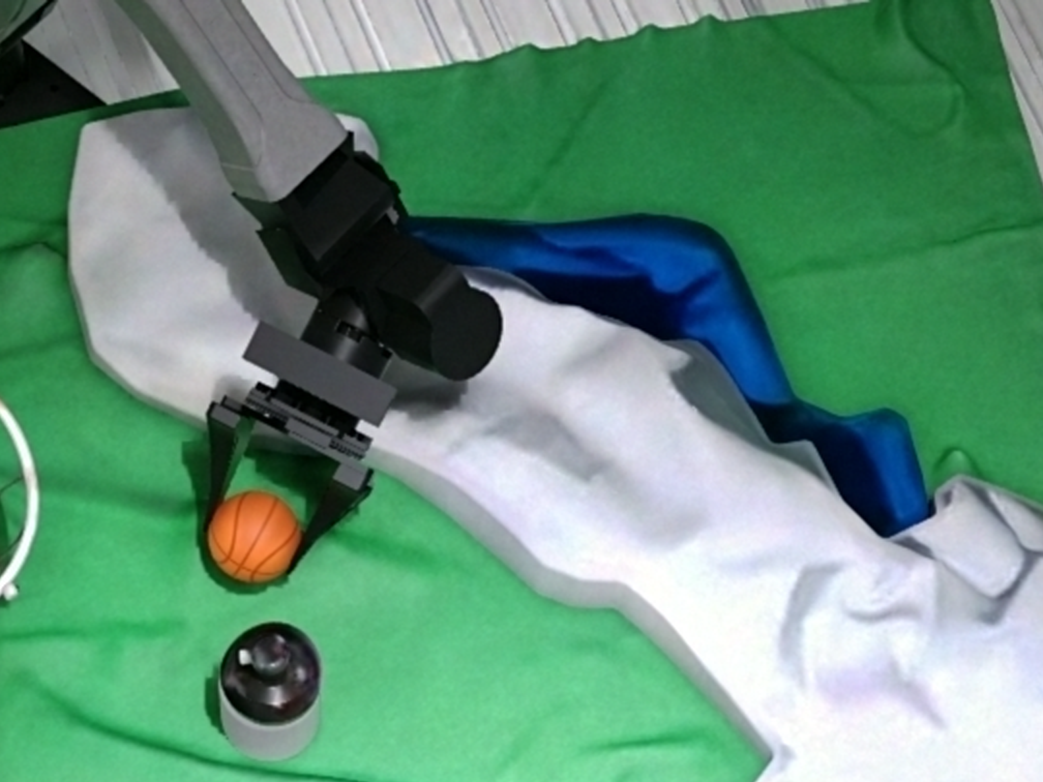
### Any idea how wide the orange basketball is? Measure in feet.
0.2 feet

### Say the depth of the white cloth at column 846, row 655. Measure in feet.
5.5 feet

